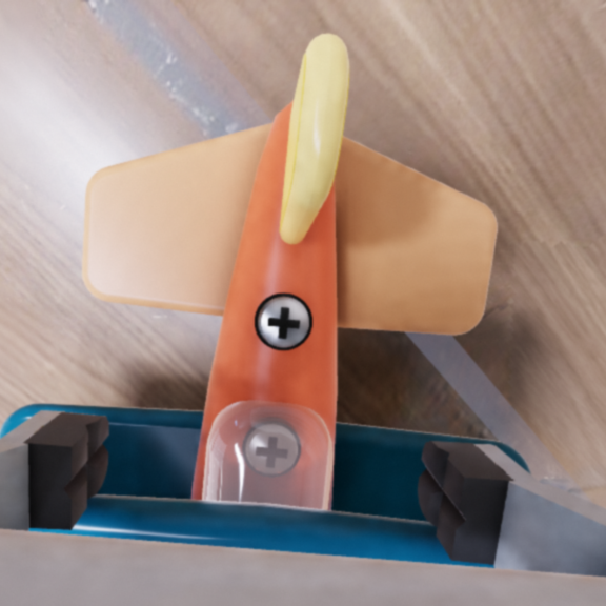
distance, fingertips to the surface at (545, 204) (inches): 8.4
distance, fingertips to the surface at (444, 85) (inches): 7.9
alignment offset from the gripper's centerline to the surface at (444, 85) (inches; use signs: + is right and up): (3.6, 5.2)
